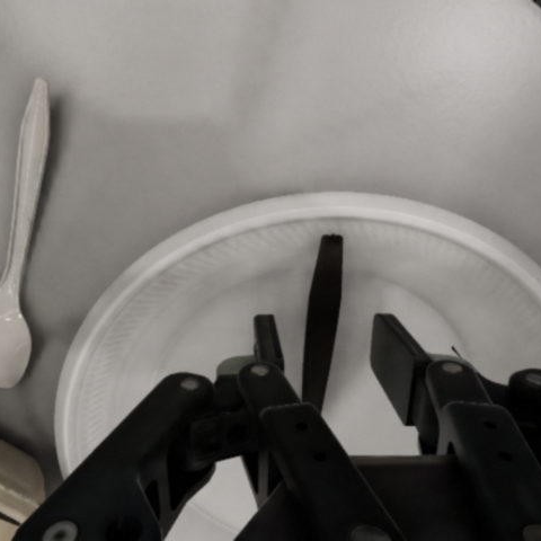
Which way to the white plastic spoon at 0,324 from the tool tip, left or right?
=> Left, I think.
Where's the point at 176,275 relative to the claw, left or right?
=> Pretty sure it's left.
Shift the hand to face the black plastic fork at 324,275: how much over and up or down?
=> Jog 0.001 meters to the right and 0.021 meters up.
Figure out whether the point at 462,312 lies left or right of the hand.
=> Going by the photo, right.
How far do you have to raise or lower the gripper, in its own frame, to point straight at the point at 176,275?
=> Approximately 0.020 meters up.
